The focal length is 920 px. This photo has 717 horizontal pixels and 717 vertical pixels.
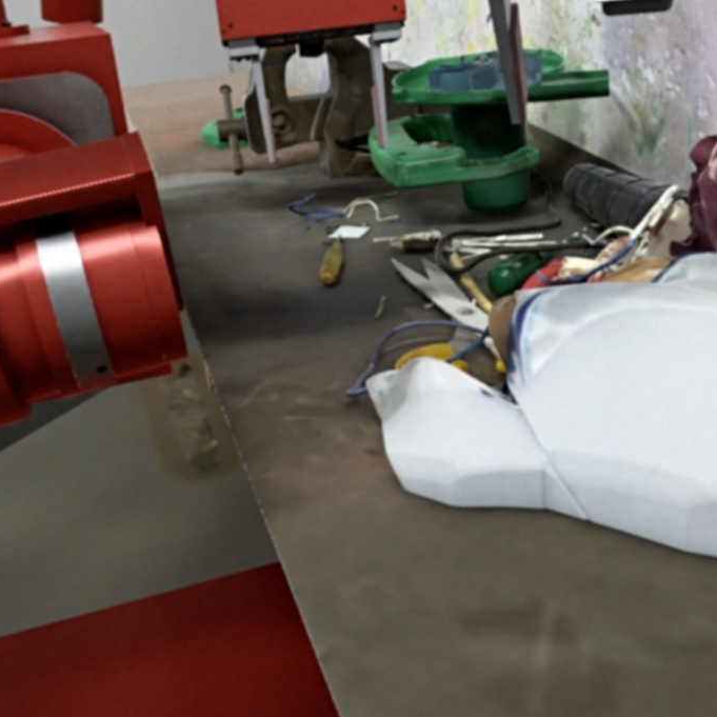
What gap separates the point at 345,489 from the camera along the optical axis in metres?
0.49

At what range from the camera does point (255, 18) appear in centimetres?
77.2

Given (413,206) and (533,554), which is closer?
(533,554)

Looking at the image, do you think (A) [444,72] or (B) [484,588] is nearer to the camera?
(B) [484,588]

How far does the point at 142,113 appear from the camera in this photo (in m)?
1.74

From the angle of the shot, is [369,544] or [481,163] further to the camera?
[481,163]

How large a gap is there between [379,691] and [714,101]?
1.992 feet

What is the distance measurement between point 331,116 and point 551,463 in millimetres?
770

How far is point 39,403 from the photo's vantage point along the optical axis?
2.298 feet

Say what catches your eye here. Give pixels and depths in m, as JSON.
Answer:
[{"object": "black power cord", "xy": [471, 266], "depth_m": 0.748}, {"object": "green fan base housing", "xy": [489, 161], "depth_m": 0.862}]

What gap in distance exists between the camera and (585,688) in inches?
13.62

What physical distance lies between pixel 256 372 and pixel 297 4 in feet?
1.12

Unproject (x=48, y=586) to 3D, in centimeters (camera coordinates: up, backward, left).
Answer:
(-40.9, -168.7, 55.8)

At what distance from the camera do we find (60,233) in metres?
0.33

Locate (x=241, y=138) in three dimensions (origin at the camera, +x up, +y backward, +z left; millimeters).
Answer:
(276, -1138, 146)

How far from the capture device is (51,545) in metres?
1.81

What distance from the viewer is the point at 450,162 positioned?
0.84 m

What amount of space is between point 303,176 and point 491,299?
0.52m
